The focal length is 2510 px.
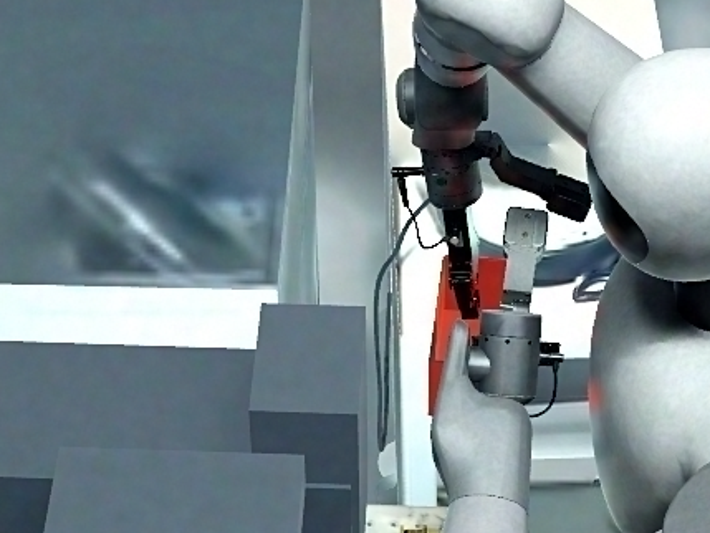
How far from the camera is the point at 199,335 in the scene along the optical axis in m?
2.846

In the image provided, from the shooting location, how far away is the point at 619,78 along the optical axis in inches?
79.02

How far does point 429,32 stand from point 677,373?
0.371 m

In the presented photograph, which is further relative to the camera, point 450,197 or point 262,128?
point 262,128

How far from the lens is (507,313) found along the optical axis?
2.344 meters

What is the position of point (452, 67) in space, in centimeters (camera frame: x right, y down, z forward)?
(8.8, -18.0, 226.9)

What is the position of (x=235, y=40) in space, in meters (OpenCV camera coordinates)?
(-0.147, -0.278, 3.091)

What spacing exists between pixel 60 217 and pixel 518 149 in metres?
0.531

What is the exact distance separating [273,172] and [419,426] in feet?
1.114

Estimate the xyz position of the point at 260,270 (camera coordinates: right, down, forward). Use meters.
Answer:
(-0.105, 0.005, 2.811)

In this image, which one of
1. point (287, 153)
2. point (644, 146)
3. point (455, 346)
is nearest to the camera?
point (644, 146)

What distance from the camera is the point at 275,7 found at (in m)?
3.135

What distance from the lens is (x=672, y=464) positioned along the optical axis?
2127 millimetres

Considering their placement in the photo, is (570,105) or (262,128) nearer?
(570,105)

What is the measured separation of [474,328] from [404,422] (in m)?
0.214

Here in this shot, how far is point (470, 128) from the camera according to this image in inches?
94.88

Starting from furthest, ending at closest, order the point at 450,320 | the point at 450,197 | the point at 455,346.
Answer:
the point at 450,320 → the point at 450,197 → the point at 455,346

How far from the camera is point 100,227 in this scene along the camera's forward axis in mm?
2862

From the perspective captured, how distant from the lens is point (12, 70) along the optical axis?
10.028 feet

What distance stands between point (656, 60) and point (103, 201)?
104.6cm

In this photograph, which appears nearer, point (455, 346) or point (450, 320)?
point (455, 346)

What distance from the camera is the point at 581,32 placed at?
87.07 inches

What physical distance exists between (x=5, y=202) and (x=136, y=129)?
0.618ft
